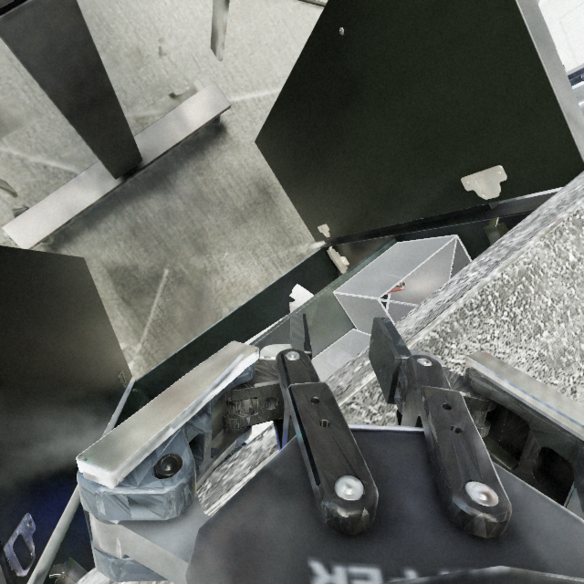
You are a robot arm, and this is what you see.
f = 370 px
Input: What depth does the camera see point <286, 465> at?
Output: 82mm
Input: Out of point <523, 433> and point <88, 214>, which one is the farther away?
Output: point <88, 214>
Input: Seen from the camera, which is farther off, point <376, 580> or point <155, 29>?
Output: point <155, 29>
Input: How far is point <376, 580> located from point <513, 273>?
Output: 246mm
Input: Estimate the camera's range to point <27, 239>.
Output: 839mm
